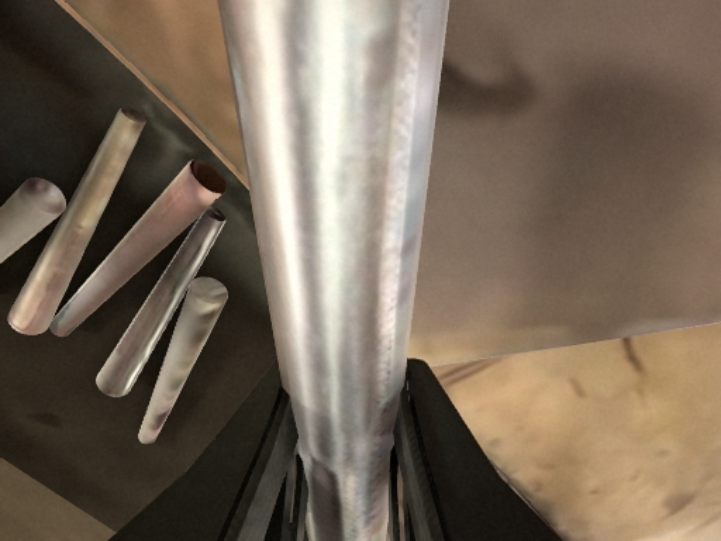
### What's the additional depth of the pale pink tapered rod at pixel (135, 250) compared with point (661, 230) in mm?
185

### Depth of point (696, 181) from the viewer in mm?
122

### How far does point (593, 451) lie from the point of view of this shot in mm?
208

### For this image, determine the depth of point (296, 295). Use mm.
68

### How far does point (189, 212) lie from the point of view of this shot in mm?
298

### Distance of point (330, 345) from camera < 200 millimeters? Yes or no?
Yes

